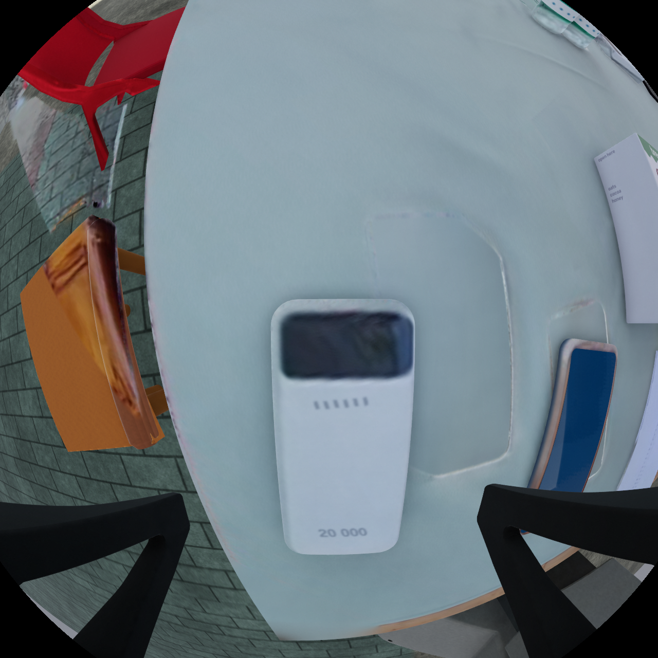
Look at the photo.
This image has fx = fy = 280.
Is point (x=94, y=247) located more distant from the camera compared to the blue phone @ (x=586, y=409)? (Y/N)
Y
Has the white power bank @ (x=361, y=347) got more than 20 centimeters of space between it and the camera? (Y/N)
N
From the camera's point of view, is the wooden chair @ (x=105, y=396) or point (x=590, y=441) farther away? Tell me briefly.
The wooden chair @ (x=105, y=396) is the farther one.
